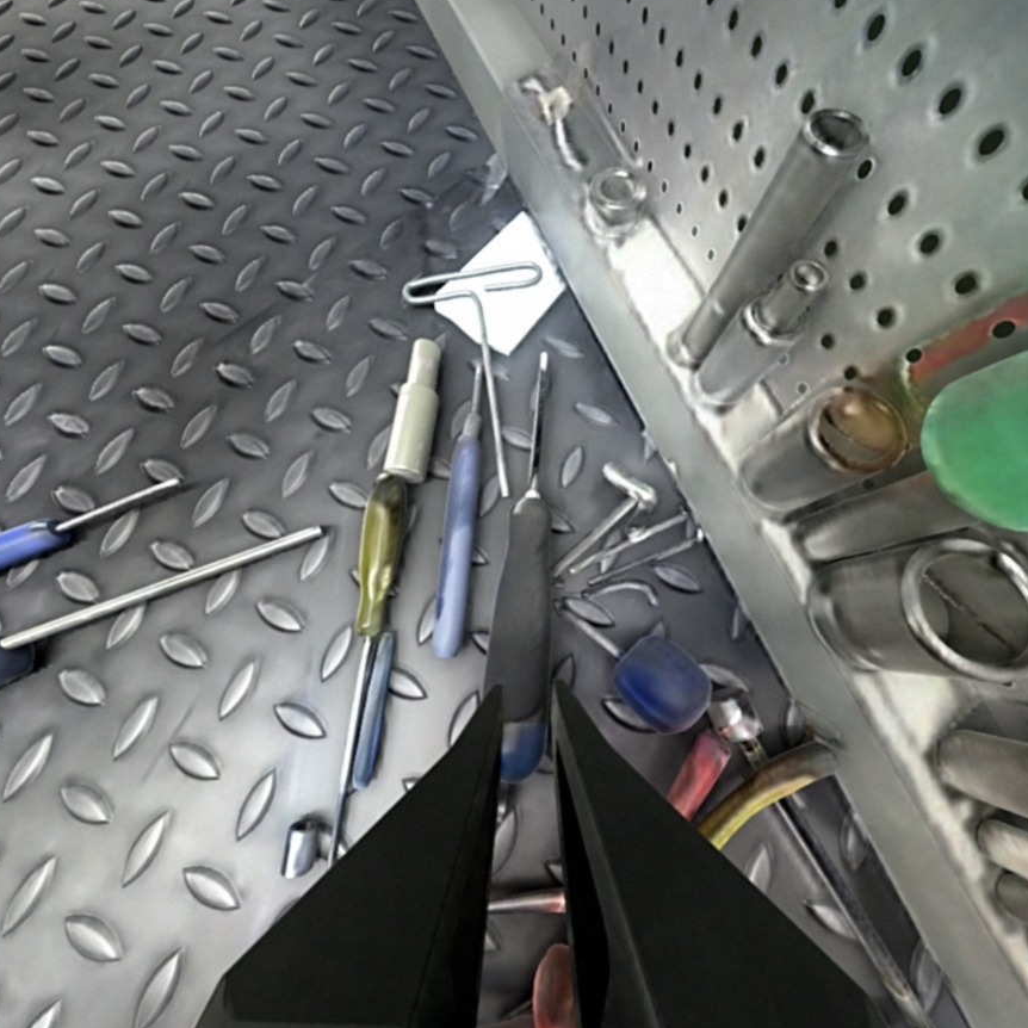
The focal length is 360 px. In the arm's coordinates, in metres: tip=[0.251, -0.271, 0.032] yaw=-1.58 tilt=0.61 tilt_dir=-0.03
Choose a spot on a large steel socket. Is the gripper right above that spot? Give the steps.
Large steel socket: pixel (874, 627)
Where the gripper would land: (525, 681)
Offset right in the picture ≈ 0.108 m
Offset up in the picture ≈ 0.022 m
Picture right, in the arm's axes = (cos(yaw), sin(yaw)) = (cos(-1.58), sin(-1.58)) = (-0.009, -1.000)
Picture up, in the arm's axes = (-sin(yaw), cos(yaw)) = (1.000, -0.009)
Move = offset right × picture right + offset up × picture up = 0.108 × (-0.009, -1.000) + 0.022 × (1.000, -0.009) = (0.021, -0.108) m
New position = tip + move = (0.251, -0.271) + (0.021, -0.108) = (0.272, -0.379) m
Distance to move = √(0.021² + (-0.108)²) = 0.110 m
Lined up (within 0.02 m)? 0.110 ≥ 0.02, so no
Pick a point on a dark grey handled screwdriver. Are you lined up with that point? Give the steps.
Dark grey handled screwdriver: pixel (533, 520)
Where the gripper would land: (525, 681)
Offset right in the picture ≈ 0.003 m
Offset up in the picture ≈ 0.067 m
Picture right, in the arm's axes = (cos(yaw), sin(yaw)) = (cos(-1.58), sin(-1.58)) = (-0.009, -1.000)
Picture up, in the arm's axes = (-sin(yaw), cos(yaw)) = (1.000, -0.009)
Move = offset right × picture right + offset up × picture up = 0.003 × (-0.009, -1.000) + 0.067 × (1.000, -0.009) = (0.067, -0.004) m
New position = tip + move = (0.251, -0.271) + (0.067, -0.004) = (0.318, -0.275) m
Distance to move = √(0.067² + (-0.004)²) = 0.067 m
Lined up (within 0.02 m)? 0.067 ≥ 0.02, so no
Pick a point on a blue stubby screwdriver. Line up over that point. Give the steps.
Blue stubby screwdriver: pixel (661, 670)
Where the gripper would land: (525, 681)
Offset right in the picture ≈ 0.052 m
Offset up in the picture ≈ 0.005 m
Picture right, in the arm's axes = (cos(yaw), sin(yaw)) = (cos(-1.58), sin(-1.58)) = (-0.009, -1.000)
Picture up, in the arm's axes = (-sin(yaw), cos(yaw)) = (1.000, -0.009)
Move = offset right × picture right + offset up × picture up = 0.052 × (-0.009, -1.000) + 0.005 × (1.000, -0.009) = (0.005, -0.052) m
New position = tip + move = (0.251, -0.271) + (0.005, -0.052) = (0.256, -0.323) m
Distance to move = √(0.005² + (-0.052)²) = 0.052 m
Lined up already (within 0.02 m)? 0.052 ≥ 0.02, so no
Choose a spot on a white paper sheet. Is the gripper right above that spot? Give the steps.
White paper sheet: pixel (503, 323)
Where the gripper would land: (525, 681)
Offset right in the picture ≈ -0.014 m
Offset up in the picture ≈ 0.193 m
Picture right, in the arm's axes = (cos(yaw), sin(yaw)) = (cos(-1.58), sin(-1.58)) = (-0.009, -1.000)
Picture up, in the arm's axes = (-sin(yaw), cos(yaw)) = (1.000, -0.009)
Move = offset right × picture right + offset up × picture up = -0.014 × (-0.009, -1.000) + 0.193 × (1.000, -0.009) = (0.193, 0.012) m
New position = tip + move = (0.251, -0.271) + (0.193, 0.012) = (0.444, -0.259) m
Distance to move = √(0.193² + 0.012²) = 0.193 m
Lined up (within 0.02 m)? 0.193 ≥ 0.02, so no
